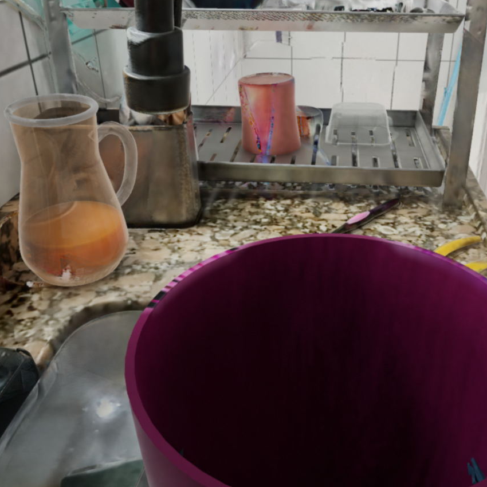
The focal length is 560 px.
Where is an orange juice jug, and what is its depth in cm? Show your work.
Pixel: (78, 206)
Edge pixels: (66, 93), (88, 283)
Apparent size = √((88 − 66)² + (283 − 93)²) = 191 px
Physical size ≈ 18.8 cm
Depth = focal length × physical size / apparent size = 560 × 18.8 / 191 = 55.1 cm
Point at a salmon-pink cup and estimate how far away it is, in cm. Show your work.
Pixel: (280, 124)
Edge pixels: (266, 72), (271, 155)
Apparent size = √((271 − 266)² + (155 − 72)²) = 83 px
Physical size ≈ 12.8 cm
Depth = focal length × physical size / apparent size = 560 × 12.8 / 83 = 86.4 cm
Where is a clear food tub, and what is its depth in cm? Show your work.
Pixel: (364, 120)
Edge pixels: (328, 123), (388, 124)
Apparent size = √((388 − 328)² + (124 − 123)²) = 60 px
Physical size ≈ 9.1 cm
Depth = focal length × physical size / apparent size = 560 × 9.1 / 60 = 84.9 cm
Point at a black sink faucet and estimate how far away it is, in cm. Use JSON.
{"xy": [164, 90], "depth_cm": 40.8}
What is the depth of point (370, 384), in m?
0.184
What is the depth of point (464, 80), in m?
0.651
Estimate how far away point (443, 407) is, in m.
0.167
